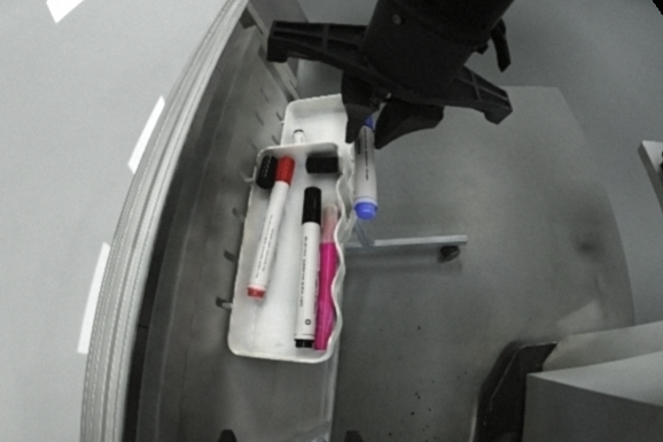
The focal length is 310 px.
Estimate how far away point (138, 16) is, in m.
0.140
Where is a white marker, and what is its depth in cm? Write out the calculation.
Location: (311, 270)
Edges: (303, 348), (311, 222)
Span in the image = sqrt((311 - 303)^2 + (348 - 222)^2) = 126 px
True span ≈ 10.5 cm
Depth = focal length * true span / span in the image = 310 * 10.5 / 126 = 25.8 cm
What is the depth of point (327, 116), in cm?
37.5
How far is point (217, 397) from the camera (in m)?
0.225
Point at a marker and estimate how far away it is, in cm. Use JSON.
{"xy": [366, 152], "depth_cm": 21.8}
